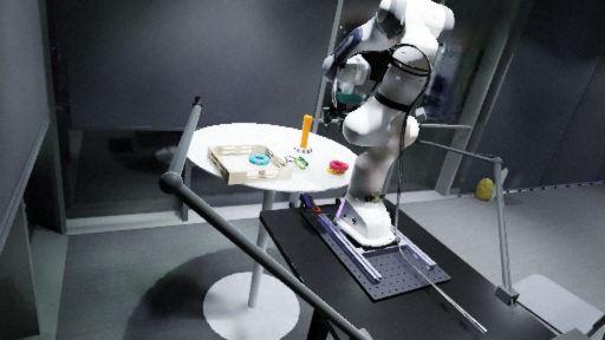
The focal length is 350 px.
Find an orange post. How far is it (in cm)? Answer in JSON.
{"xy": [299, 148], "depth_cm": 184.5}
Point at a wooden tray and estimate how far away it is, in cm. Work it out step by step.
Pixel: (233, 163)
Endpoints: (213, 165), (285, 162)
Span in pixels = √((285 − 213)² + (165 − 162)²) = 72 px
True span ≈ 31.0 cm
Distance from the camera = focal length × true span ÷ span in pixels = 350 × 31.0 ÷ 72 = 150.7 cm
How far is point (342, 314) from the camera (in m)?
0.899
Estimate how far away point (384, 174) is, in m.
1.123
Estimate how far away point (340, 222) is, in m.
1.183
